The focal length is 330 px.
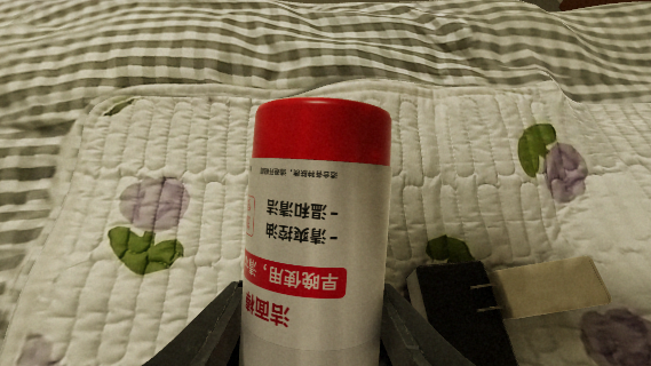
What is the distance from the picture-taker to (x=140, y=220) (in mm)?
222

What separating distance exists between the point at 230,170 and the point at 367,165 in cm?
20.2

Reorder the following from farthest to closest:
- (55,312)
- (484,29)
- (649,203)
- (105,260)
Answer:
(484,29), (649,203), (105,260), (55,312)

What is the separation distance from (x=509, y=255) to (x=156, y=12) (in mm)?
373

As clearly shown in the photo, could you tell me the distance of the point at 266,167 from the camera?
0.071 m

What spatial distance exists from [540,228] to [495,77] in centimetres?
13.4

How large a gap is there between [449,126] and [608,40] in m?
0.251

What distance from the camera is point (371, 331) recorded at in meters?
0.074

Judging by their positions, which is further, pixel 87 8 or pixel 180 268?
pixel 87 8

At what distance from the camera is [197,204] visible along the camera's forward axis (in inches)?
9.45

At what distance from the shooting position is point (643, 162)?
273 mm

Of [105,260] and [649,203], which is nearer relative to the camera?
[105,260]

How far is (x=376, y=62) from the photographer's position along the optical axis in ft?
0.926

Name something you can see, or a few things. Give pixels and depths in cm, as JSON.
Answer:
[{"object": "white bottle", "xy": [288, 263], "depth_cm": 6.8}]

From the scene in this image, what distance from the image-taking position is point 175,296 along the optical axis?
0.672 ft

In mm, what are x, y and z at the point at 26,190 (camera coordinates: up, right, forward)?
(-6, -220, 232)

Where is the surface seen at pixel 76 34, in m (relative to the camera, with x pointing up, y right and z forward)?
(0.134, -0.227, 0.291)

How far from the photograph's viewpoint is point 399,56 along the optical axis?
0.295 meters
